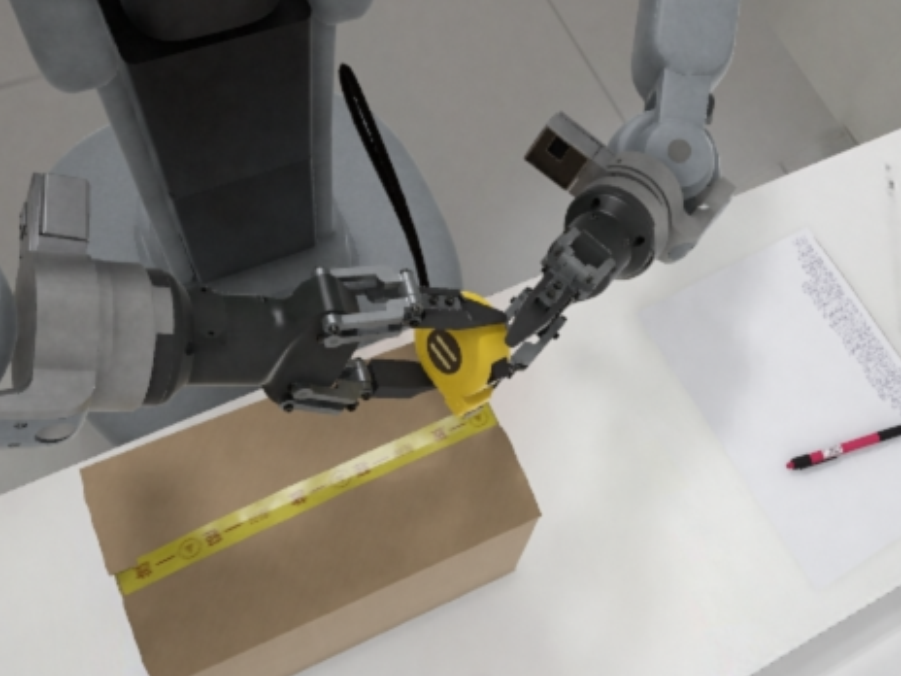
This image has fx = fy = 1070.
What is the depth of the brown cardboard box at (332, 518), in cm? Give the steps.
Physical size ≈ 26.3 cm
Endpoints: (122, 600), (514, 448)
Size in pixels = √((514 − 122)² + (600 − 448)²) = 420 px
Depth = focal length × physical size ÷ size in pixels = 1070 × 26.3 ÷ 420 = 67.0 cm
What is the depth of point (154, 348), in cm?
51.2
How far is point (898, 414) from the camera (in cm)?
101.9
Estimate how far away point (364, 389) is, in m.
0.635
